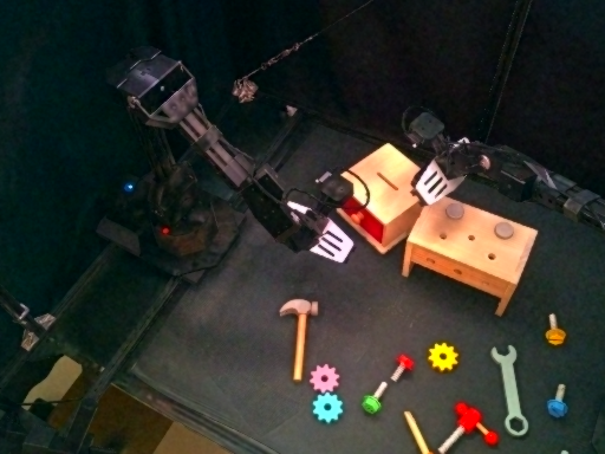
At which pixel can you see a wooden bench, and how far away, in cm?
[503, 267], 107.1 cm

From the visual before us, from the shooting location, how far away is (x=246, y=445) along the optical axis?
3.429ft

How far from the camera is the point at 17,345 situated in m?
1.16

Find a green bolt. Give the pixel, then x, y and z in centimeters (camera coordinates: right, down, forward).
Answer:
(373, 406), at (12.3, 30.9, 104.2)

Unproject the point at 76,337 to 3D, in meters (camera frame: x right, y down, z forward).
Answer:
(-0.440, 0.215, 1.174)

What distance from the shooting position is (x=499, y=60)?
3.616 feet

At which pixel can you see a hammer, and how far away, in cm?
[303, 307], 115.7 cm

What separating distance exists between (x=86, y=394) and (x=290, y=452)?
0.38 metres

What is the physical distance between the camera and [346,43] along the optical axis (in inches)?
49.22

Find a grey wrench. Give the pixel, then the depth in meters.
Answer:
(506,364), 1.093 meters

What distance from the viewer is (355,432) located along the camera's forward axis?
41.28 inches

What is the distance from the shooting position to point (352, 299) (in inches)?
46.92

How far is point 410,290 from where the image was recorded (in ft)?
3.93

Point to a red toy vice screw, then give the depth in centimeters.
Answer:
(473, 416), 102.9 centimeters

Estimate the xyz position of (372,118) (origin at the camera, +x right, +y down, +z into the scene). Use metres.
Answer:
(0.161, -0.248, 1.386)

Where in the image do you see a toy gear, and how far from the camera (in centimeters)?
[449, 360], 110.3 centimeters

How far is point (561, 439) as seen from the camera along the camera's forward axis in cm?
102.7

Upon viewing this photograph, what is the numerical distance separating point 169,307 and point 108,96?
0.43 m

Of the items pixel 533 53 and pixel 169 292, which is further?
pixel 169 292

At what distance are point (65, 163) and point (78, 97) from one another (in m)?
0.13

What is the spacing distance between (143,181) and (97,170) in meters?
0.10

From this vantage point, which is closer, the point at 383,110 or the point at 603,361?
the point at 603,361

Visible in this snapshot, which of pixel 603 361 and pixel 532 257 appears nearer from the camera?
pixel 603 361
